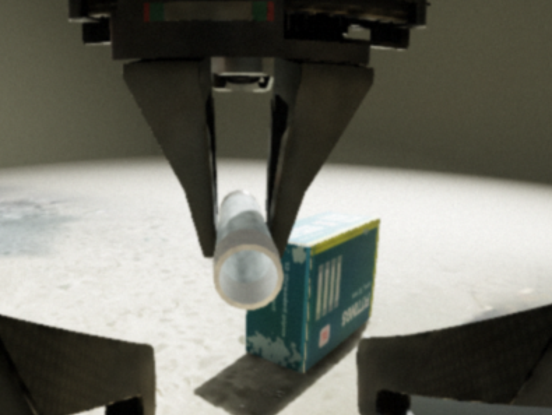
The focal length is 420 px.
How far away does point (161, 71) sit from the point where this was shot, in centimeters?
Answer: 10.1 cm
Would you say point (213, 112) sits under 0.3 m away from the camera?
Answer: yes
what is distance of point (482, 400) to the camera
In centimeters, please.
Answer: 4.0 cm
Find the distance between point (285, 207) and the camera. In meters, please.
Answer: 0.137 m
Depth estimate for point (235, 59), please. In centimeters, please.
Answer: 20.0 cm
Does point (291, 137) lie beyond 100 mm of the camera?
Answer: yes
